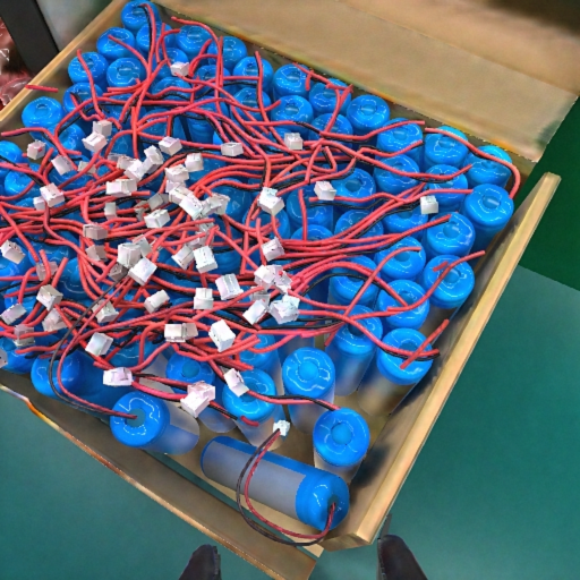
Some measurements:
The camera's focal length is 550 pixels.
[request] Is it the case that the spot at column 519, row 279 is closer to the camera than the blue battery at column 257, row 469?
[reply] No
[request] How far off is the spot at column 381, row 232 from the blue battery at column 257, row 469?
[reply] 97 mm
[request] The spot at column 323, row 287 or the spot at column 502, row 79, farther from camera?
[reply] The spot at column 502, row 79
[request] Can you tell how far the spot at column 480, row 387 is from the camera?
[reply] 245 mm
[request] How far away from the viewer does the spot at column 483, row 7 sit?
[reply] 363 mm
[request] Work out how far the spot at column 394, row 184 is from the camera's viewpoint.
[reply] 211 mm
